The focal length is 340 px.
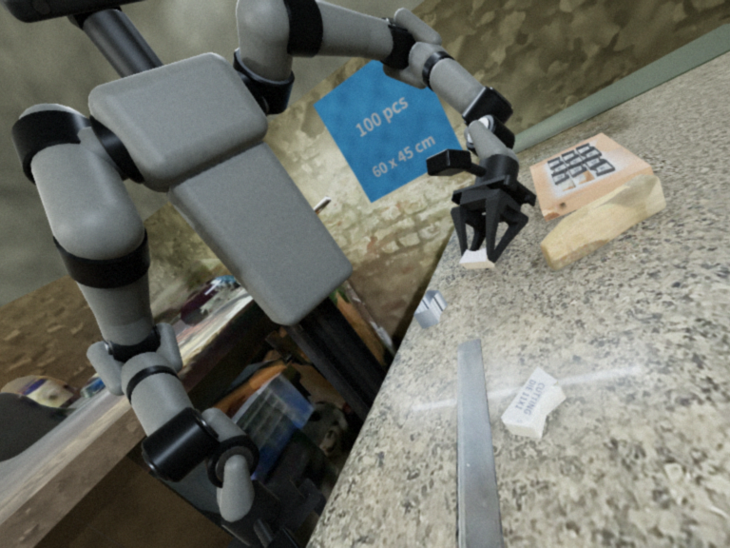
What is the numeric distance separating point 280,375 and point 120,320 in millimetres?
994

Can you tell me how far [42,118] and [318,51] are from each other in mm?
385

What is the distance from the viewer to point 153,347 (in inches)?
24.73

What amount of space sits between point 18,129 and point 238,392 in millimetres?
1166

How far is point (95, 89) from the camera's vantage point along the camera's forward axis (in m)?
0.47

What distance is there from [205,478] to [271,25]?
129.6 cm

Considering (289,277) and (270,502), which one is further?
(289,277)

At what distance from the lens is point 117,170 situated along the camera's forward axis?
1.671 feet

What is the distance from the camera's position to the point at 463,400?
0.28 meters

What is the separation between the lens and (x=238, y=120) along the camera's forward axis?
0.54 metres

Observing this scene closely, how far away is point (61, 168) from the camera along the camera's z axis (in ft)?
1.49

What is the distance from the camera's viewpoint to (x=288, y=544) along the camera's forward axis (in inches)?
15.66

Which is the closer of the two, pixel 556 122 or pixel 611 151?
pixel 611 151

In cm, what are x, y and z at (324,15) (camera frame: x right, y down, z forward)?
(-5.8, -41.1, 55.6)

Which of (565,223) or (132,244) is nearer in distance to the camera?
(565,223)

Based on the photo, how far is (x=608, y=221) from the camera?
0.33m

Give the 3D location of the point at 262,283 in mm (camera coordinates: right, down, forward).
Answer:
(-158, 15, 578)
